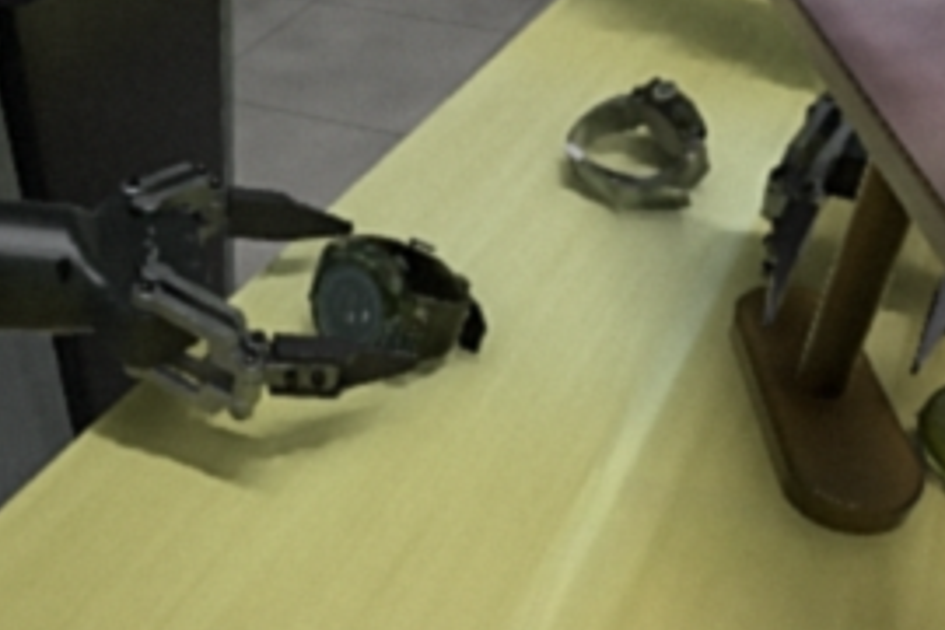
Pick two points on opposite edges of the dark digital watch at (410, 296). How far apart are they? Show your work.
Actual size ≈ 7.3 cm
Opposite edges: (315, 273), (482, 315)
Size in pixels = √((482 − 315)² + (315 − 273)²) = 172 px
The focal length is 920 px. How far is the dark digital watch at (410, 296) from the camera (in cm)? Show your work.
Depth = focal length × actual size / size in pixels = 920 × 7.3 / 172 = 39.0 cm
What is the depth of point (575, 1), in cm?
67.8
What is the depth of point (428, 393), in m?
0.38
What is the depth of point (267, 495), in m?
0.34
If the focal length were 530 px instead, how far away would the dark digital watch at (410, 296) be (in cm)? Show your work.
Depth = focal length × actual size / size in pixels = 530 × 7.3 / 172 = 22.5 cm
